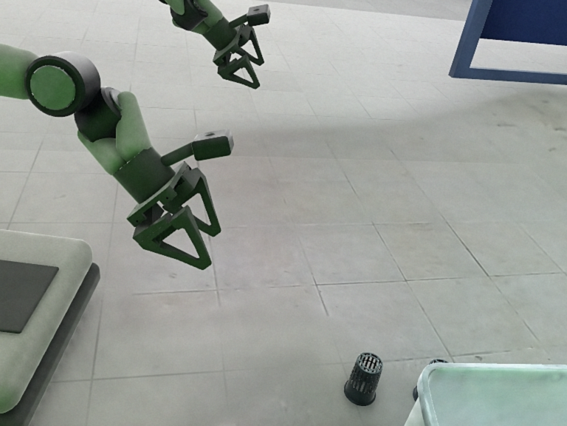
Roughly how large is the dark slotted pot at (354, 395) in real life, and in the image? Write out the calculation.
Actual size ≈ 12.8 cm
Opposite edges: (354, 403), (376, 355)
Size in pixels = sqrt((376 - 354)^2 + (403 - 355)^2) = 53 px
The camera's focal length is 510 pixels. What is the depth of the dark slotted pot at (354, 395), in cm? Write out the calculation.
Depth = focal length * actual size / size in pixels = 510 * 12.8 / 53 = 123.2 cm
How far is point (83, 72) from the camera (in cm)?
54.8
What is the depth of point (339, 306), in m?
1.498
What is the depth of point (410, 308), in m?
1.535
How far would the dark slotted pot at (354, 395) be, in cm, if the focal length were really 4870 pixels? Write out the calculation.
Depth = focal length * actual size / size in pixels = 4870 * 12.8 / 53 = 1176.2 cm
